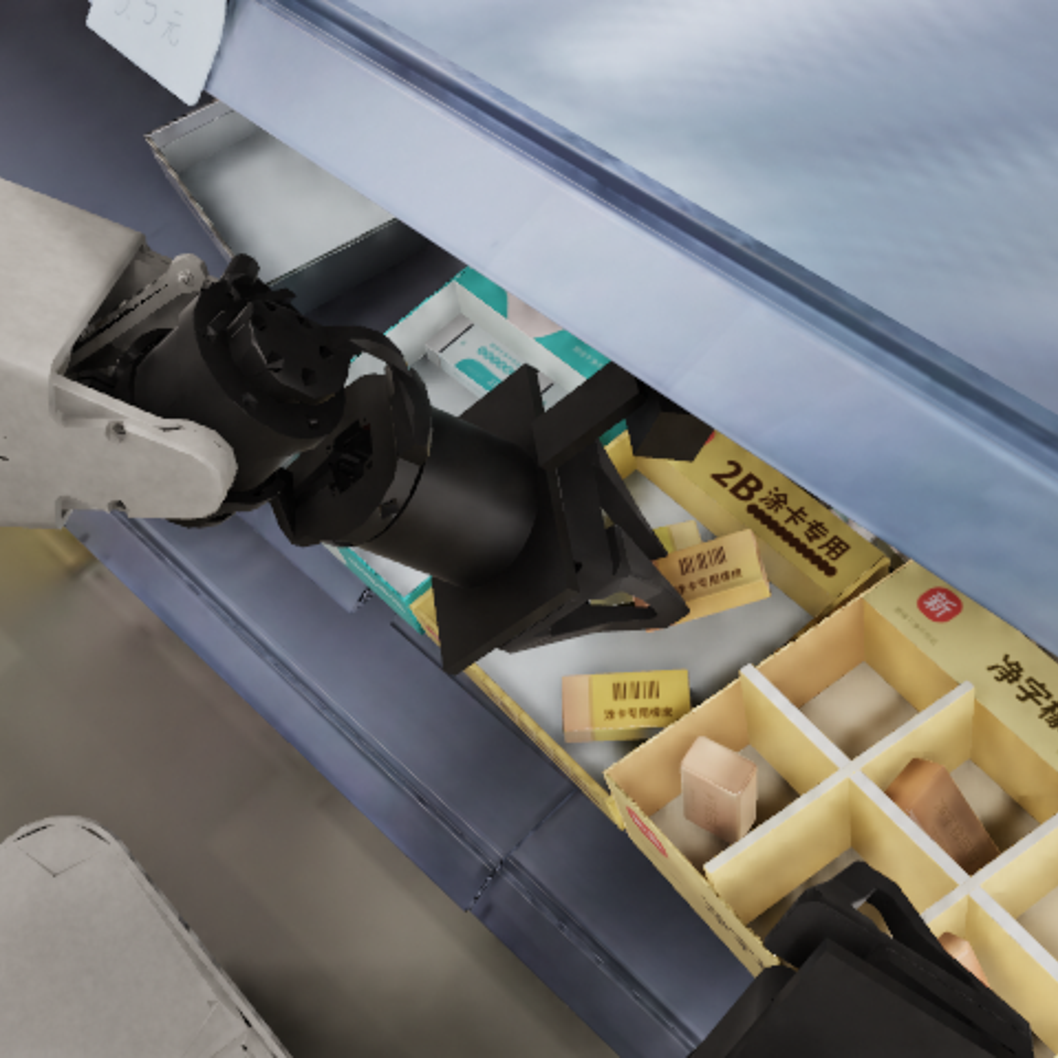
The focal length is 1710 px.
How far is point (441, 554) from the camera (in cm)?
60.5
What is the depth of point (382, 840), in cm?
124.0
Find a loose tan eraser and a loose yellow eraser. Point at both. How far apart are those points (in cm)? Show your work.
Loose tan eraser: pixel (728, 787), depth ≈ 62.5 cm
Loose yellow eraser: pixel (726, 583), depth ≈ 67.4 cm
Offset across the image ≈ 7.4 cm
Depth offset = 67.4 − 62.5 = 4.9 cm
Straight-line distance = √(offset across the image² + depth offset²) = √(7.4² + 4.9²) = 8.9 cm
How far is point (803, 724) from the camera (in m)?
0.623
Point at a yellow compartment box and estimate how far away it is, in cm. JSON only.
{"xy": [1001, 889], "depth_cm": 59.5}
